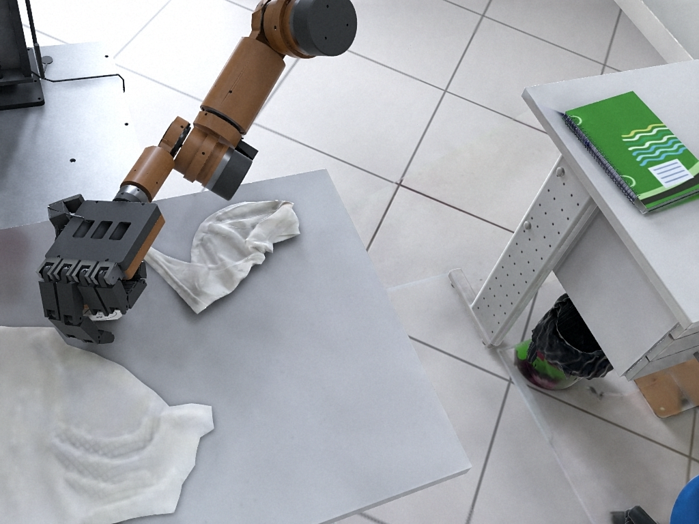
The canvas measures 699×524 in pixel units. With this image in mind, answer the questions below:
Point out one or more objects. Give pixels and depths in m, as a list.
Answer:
- green spiral notebook (642, 165): 1.544 m
- grey desk drawer (646, 368): 1.605 m

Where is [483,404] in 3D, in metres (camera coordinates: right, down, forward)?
(0.356, 0.377, 2.009)

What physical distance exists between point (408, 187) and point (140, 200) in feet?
4.57

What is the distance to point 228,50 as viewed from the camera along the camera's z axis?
102.56 inches

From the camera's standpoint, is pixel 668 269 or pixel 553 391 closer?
pixel 668 269

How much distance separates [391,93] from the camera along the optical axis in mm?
2637

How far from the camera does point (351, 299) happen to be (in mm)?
1251

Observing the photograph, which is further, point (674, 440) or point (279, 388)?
point (674, 440)

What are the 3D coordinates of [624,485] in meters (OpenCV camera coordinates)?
(0.707, 0.575, 1.950)

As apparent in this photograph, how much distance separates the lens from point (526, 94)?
1.65 metres

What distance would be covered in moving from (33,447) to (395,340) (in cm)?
55.4

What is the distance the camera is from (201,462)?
3.453ft

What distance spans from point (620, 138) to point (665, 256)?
0.29 meters

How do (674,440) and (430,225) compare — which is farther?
(430,225)

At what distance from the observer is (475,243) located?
91.29 inches

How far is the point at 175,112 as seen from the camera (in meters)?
2.40

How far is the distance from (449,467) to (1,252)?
2.501 feet

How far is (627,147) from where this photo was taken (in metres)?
1.57
